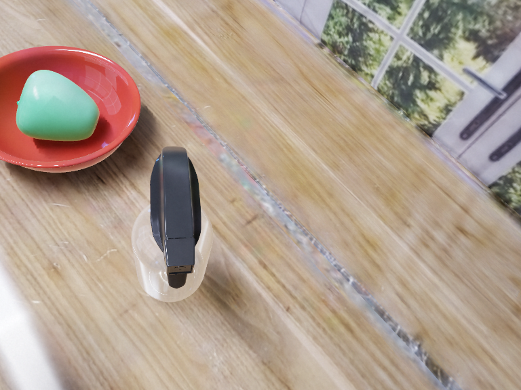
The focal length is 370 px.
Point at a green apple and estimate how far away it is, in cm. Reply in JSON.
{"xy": [43, 96], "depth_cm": 35.1}
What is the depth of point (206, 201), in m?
0.417
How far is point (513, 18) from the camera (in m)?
0.401
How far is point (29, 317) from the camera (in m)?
0.322
